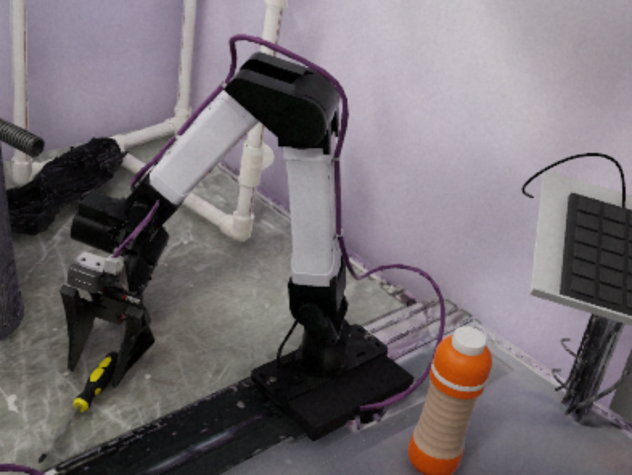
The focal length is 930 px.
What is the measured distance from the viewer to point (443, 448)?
1140mm

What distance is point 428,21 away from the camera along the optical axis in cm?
137.5

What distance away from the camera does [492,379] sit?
4.412 ft

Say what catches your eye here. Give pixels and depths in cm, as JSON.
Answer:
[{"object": "orange drink bottle", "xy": [446, 409], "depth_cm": 110.9}, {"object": "black bag", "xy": [73, 181], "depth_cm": 158.7}]

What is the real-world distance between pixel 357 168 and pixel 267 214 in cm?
18.6

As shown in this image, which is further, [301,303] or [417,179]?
[417,179]

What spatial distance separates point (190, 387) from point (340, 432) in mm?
207

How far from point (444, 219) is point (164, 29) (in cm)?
69.3

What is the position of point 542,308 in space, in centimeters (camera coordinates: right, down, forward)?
(32.9, 10.2, 137.9)

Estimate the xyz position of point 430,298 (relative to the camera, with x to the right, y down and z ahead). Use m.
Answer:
(0.180, 0.096, 1.491)

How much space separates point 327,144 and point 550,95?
0.36 m

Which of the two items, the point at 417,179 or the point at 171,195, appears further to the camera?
the point at 417,179

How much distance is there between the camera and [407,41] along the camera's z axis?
141.5cm

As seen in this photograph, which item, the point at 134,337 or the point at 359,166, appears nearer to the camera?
the point at 134,337

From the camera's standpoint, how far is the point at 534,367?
4.574 ft

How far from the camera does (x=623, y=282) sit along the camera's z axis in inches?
38.08

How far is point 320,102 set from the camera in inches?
41.72

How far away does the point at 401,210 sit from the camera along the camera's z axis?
1.53m
